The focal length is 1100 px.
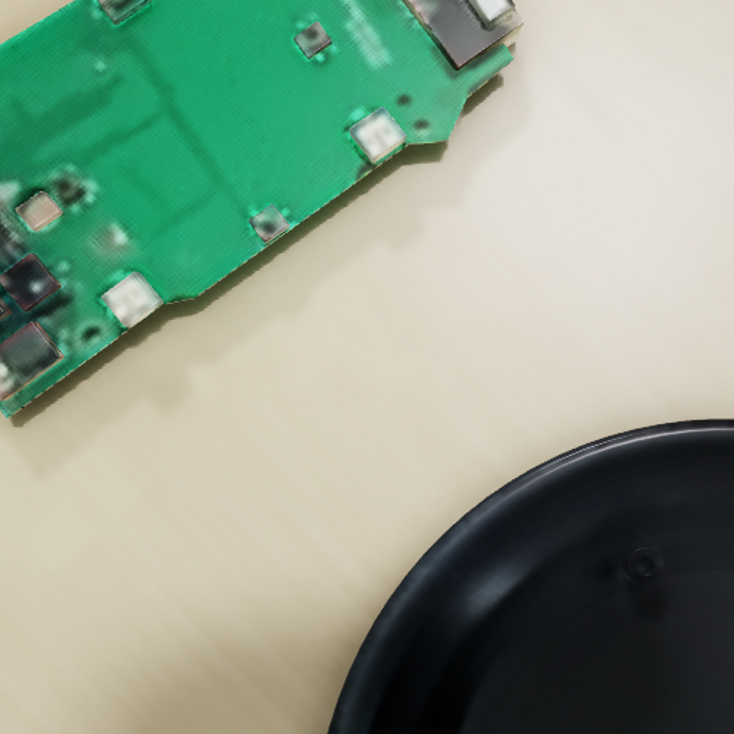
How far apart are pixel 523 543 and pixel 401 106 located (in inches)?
3.27

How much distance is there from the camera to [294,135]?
0.671ft

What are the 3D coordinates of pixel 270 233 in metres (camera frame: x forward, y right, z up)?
(0.202, -0.017, 0.024)

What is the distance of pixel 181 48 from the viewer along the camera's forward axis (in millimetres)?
206

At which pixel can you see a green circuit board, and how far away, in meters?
[283,107], 0.205 meters

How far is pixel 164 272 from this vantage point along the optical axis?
20.5cm

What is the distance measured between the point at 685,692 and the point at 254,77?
139mm

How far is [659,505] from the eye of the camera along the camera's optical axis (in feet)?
0.655

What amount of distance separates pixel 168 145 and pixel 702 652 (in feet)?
0.447

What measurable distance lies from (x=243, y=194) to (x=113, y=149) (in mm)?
25

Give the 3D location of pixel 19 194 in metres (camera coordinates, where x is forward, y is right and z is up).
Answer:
(0.208, -0.062, 0.031)

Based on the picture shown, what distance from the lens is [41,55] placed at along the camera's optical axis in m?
0.208

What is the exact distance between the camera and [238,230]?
0.671 ft

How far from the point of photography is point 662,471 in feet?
0.641

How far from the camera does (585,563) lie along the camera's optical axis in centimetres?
20.3
